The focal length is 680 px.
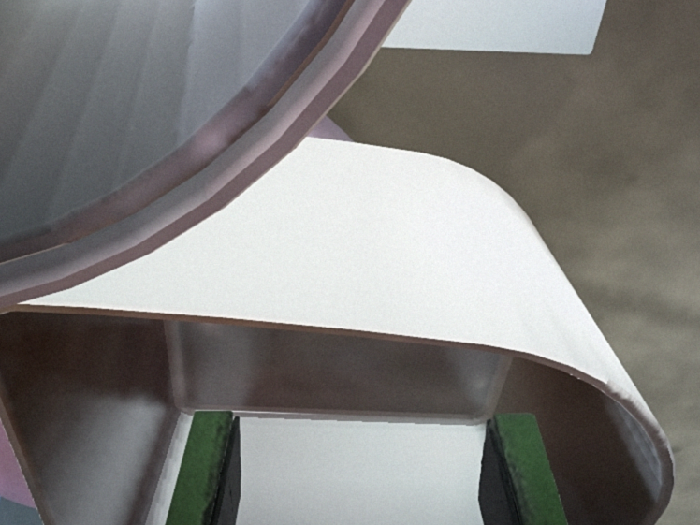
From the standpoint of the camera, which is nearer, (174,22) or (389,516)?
(174,22)

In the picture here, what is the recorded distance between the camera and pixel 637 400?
0.092m

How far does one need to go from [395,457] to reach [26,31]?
0.440 feet

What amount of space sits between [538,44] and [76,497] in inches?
4.14

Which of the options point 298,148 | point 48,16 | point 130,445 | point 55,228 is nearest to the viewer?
point 55,228

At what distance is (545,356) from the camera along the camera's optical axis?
0.279ft

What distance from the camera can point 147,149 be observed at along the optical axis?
47 millimetres

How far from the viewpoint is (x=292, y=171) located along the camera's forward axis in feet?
0.372

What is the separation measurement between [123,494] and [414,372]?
7.2 cm

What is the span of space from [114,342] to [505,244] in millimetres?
73

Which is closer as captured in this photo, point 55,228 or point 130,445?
point 55,228

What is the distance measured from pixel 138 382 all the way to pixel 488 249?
0.267 feet

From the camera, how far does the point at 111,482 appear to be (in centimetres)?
13.4

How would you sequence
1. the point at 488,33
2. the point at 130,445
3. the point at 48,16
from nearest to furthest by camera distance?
the point at 48,16 < the point at 488,33 < the point at 130,445

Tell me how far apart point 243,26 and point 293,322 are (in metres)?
0.041

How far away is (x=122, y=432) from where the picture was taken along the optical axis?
0.137m

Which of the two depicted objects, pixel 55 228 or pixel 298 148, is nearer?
pixel 55 228

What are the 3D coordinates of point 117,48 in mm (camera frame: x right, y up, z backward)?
(-21, 20, -63)

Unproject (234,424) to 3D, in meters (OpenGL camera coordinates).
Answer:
(-0.021, -0.029, -0.122)

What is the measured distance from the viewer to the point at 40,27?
0.237 feet

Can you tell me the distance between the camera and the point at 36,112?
60mm

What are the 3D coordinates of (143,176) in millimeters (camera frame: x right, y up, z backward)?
(-14, 6, -45)

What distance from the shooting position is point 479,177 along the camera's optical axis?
130 mm
